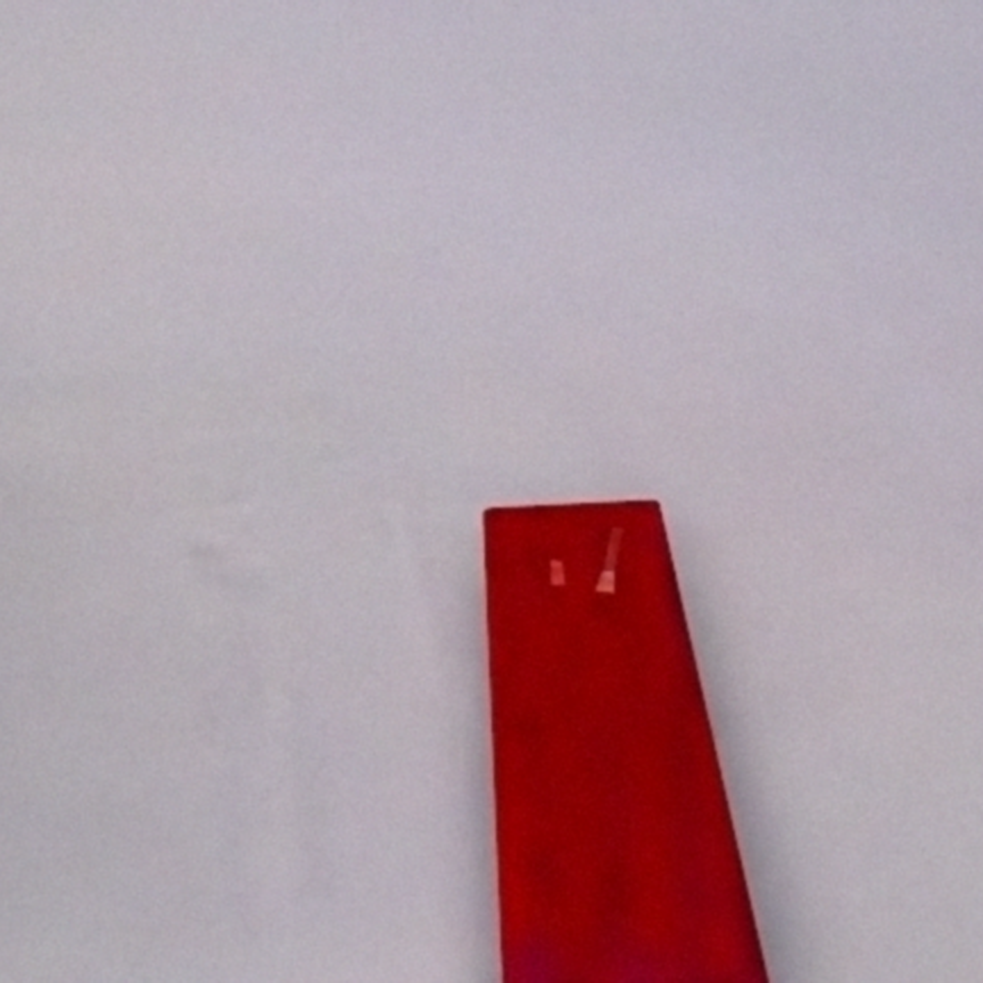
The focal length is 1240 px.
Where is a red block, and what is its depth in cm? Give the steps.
Location: (631, 874)
Edge pixels: (491, 750), (714, 740)
Size in pixels = √((714 - 491)² + (750 - 740)²) = 223 px
Physical size ≈ 2.9 cm
Distance = focal length · physical size / size in pixels = 1240 · 2.9 / 223 = 16.1 cm
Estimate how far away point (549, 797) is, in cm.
15.6
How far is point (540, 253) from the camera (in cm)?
30.6
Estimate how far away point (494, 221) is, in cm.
31.9
